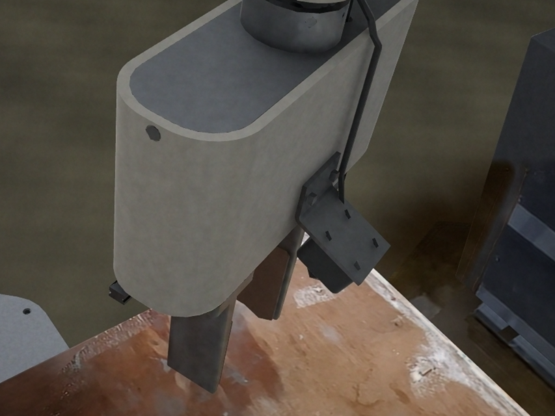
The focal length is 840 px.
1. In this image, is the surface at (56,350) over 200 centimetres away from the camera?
no
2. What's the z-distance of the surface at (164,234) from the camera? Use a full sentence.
Looking through the camera, the surface at (164,234) is about 26.6 centimetres away.
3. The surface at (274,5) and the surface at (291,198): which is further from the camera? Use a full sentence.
Between the surface at (274,5) and the surface at (291,198), the object deeper in the scene is the surface at (291,198).
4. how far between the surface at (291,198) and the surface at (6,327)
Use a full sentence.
The distance of the surface at (291,198) from the surface at (6,327) is about 106.5 centimetres.
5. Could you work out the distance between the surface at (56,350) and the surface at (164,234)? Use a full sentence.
From the surface at (56,350) to the surface at (164,234) it is 104.5 centimetres.
